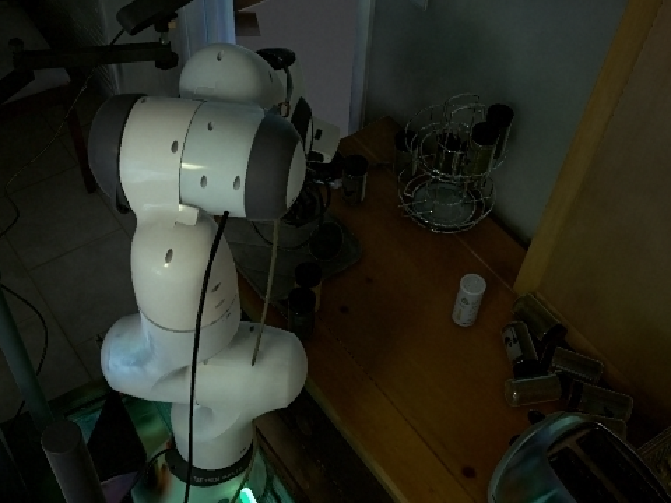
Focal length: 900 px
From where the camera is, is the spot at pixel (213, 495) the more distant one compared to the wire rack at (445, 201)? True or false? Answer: False
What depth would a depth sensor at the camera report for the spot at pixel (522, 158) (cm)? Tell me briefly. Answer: The depth is 158cm.
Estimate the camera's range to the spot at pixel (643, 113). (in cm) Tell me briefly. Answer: 118cm, roughly.
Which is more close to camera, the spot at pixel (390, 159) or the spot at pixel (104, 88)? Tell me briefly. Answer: The spot at pixel (390, 159) is the nearer one.
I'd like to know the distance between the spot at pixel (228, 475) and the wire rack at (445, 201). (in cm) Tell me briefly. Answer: Roughly 68cm.
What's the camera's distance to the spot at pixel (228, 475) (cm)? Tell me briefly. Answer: About 126cm.
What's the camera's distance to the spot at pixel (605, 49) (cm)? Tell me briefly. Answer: Somewhere near 130cm.
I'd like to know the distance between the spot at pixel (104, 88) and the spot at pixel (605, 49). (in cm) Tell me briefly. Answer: Around 212cm.
